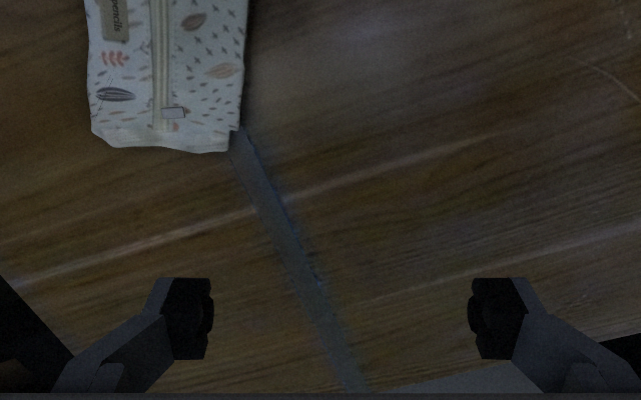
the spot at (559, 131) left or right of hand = right
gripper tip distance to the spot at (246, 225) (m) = 0.20
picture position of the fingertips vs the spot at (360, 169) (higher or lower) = lower
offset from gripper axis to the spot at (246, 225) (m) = left by 0.06, then down by 0.09
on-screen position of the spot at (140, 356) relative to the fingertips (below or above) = below
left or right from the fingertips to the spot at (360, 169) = right
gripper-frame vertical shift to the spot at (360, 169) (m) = down by 0.04
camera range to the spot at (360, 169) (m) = 0.31
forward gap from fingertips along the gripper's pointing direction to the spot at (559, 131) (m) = 0.17
